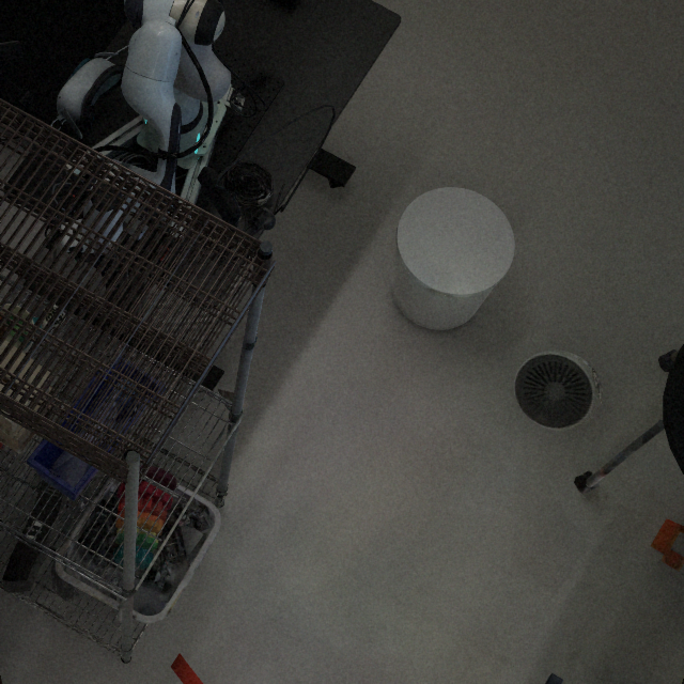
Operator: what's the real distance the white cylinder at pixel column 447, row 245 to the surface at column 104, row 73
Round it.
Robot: 112 cm.
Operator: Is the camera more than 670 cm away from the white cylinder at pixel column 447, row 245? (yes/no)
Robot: No.
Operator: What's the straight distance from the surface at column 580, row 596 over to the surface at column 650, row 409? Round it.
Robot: 61 cm.
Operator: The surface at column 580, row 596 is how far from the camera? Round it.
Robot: 506 cm.
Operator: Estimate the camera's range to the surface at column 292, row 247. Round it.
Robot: 538 cm.
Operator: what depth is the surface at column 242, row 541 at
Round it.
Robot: 501 cm.
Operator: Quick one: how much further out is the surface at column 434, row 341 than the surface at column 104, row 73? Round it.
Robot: 82 cm.
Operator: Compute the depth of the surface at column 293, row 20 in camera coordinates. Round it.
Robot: 481 cm.
